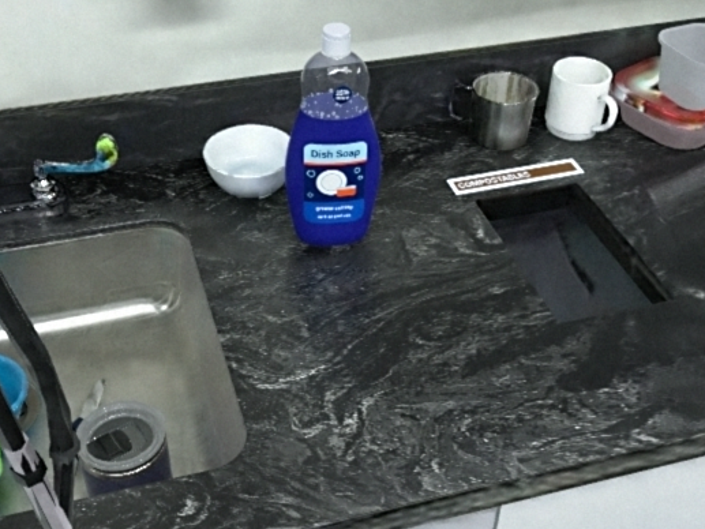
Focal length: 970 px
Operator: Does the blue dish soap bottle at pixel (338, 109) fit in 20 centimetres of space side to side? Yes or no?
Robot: Yes.
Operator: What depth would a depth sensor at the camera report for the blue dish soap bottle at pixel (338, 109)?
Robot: Approx. 103.4 centimetres.
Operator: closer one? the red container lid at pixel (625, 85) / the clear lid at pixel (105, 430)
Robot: The clear lid.
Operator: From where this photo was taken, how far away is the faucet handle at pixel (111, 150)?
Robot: Approx. 115.2 centimetres.
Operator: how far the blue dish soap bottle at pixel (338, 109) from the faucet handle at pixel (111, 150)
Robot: Approx. 29.3 centimetres.
